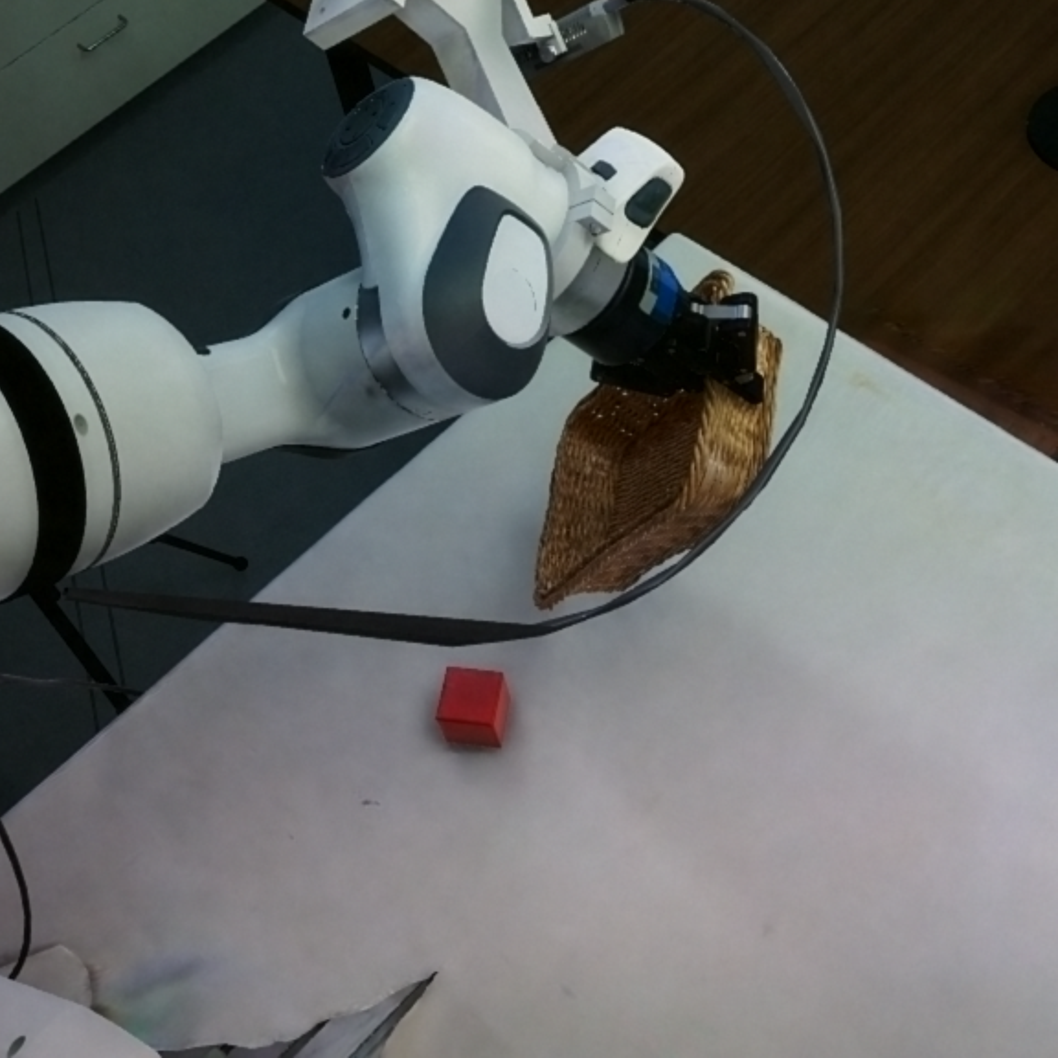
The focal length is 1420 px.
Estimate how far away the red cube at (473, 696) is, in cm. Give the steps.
Real span ≈ 6.7 cm
Edges: (468, 745), (477, 670)
Span in the image = √((477 − 468)² + (745 − 670)²) = 76 px
Distance = focal length × real span ÷ span in the image = 1420 × 6.7 ÷ 76 = 125.2 cm
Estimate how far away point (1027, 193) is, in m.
1.483
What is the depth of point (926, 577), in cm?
123.1
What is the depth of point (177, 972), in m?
1.118
